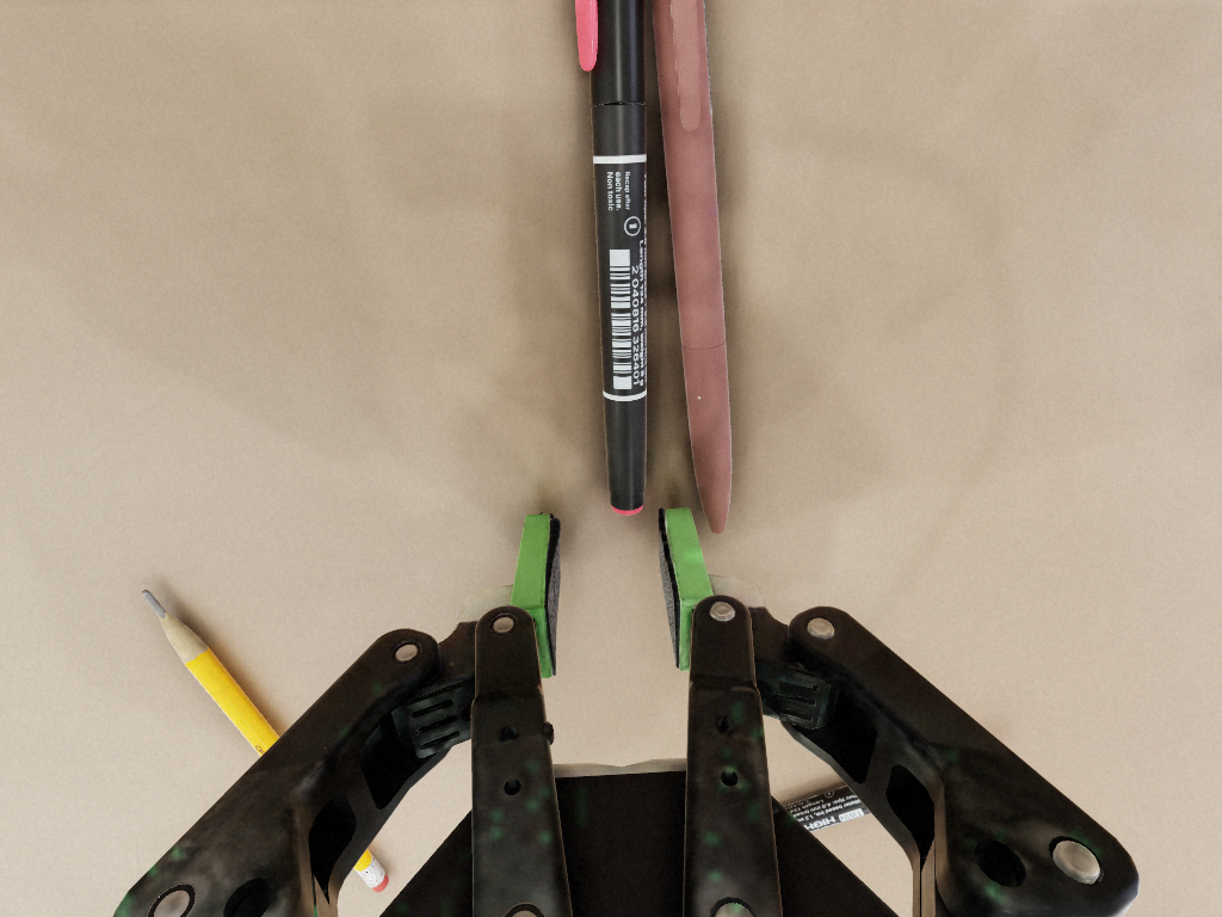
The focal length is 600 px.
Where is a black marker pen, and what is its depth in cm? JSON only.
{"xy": [625, 204], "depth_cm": 12.1}
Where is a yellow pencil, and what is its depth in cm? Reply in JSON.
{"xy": [191, 654], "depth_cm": 18.2}
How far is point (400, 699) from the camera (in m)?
0.110
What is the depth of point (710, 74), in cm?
12.0
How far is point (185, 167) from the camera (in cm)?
12.5
